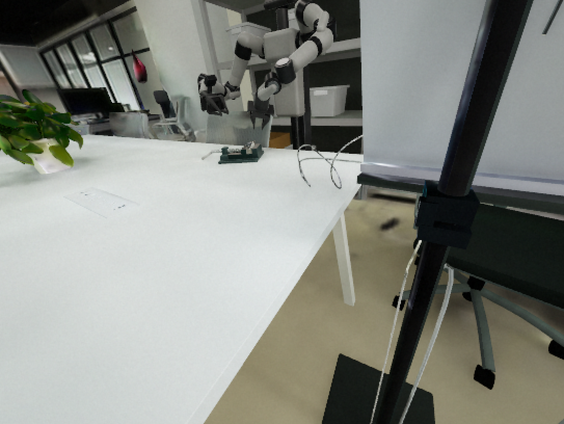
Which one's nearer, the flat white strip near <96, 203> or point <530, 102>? point <530, 102>
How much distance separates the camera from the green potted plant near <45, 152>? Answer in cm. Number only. 87.0
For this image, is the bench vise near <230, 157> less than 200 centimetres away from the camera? yes
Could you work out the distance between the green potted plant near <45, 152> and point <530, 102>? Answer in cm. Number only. 134.6
